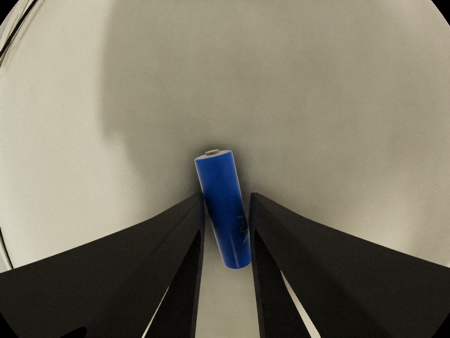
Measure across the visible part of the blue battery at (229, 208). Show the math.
Real size ~ 1.3 cm
Edge pixels: (208, 213), (243, 205)
Size in pixels = sqrt((243 - 208)**2 + (213 - 205)**2) = 36 px
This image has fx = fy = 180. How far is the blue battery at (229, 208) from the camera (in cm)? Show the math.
Distance = focal length * real size / size in pixels = 180 * 1.3 / 36 = 6.5 cm
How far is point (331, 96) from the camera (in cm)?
6.6
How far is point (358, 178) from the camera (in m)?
0.074
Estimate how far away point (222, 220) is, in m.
0.065
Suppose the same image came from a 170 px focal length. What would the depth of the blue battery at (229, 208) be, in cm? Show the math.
Distance = focal length * real size / size in pixels = 170 * 1.3 / 36 = 6.1 cm
